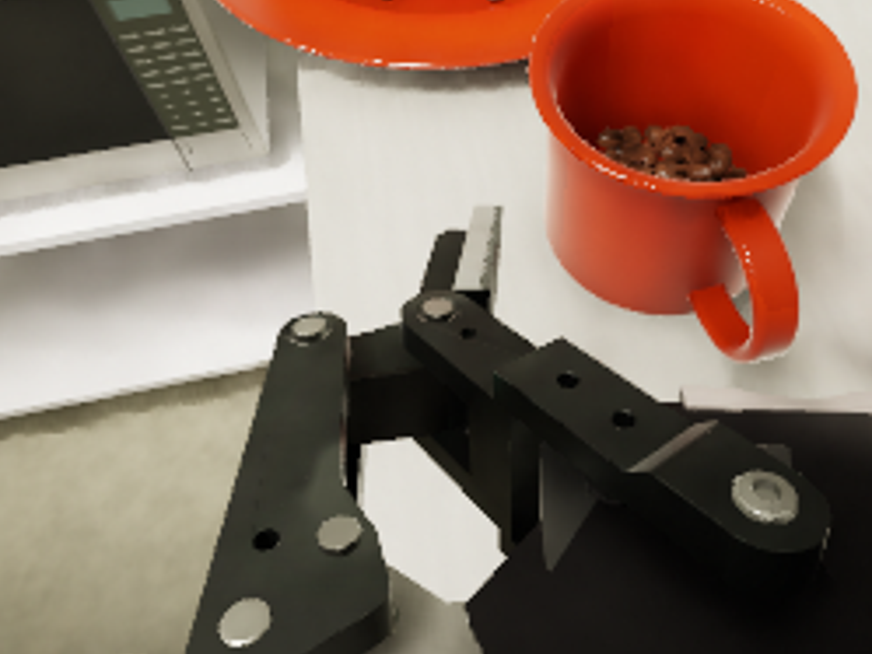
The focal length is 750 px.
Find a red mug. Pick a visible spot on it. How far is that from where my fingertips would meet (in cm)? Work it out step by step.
Where the fingertips would meet: pixel (695, 213), depth ≈ 17.0 cm
Red mug: pixel (632, 208), depth ≈ 20.7 cm
Ahead = object depth - fingertip depth = 20.7 - 17.0 = 3.7 cm
Right of the fingertips ≈ -0.7 cm
Down from the fingertips ≈ -0.3 cm
Distance = √(ahead² + right² + down²) = √(3.7² + (-0.7)² + (-0.3)²) = 3.8 cm
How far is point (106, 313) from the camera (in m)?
1.18
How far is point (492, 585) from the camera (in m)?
0.08
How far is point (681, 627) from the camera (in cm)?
6.9
